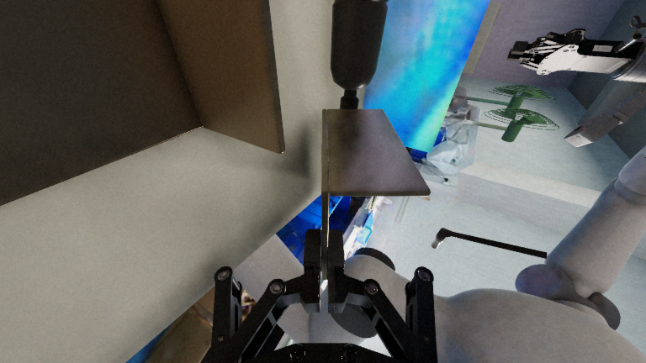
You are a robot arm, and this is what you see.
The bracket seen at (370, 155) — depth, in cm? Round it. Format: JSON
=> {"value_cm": 9}
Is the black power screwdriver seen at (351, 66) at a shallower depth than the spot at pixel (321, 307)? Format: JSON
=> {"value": true}
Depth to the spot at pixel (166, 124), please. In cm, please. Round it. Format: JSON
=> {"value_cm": 7}
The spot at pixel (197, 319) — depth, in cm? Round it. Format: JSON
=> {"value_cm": 114}
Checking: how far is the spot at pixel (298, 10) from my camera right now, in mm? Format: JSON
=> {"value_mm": 100}
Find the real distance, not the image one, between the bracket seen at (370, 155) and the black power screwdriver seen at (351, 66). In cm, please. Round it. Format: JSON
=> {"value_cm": 7}
